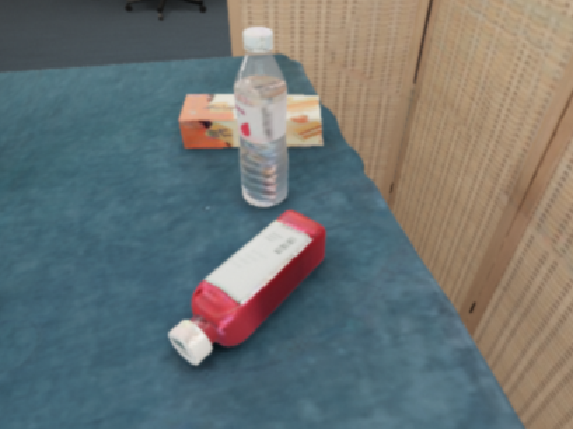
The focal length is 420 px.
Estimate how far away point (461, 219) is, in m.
1.052
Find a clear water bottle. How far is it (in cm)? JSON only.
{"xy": [269, 135], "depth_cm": 50.7}
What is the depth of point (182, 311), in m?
0.452
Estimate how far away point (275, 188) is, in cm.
56.3
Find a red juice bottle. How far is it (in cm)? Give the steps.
Position in the image: (289, 248)
Opposite edges: (203, 330), (313, 220)
Apparent size = √((313 − 203)² + (330 − 220)²) = 156 px
Real size ≈ 16.7 cm
Distance = focal length × real size / apparent size = 420 × 16.7 / 156 = 45.0 cm
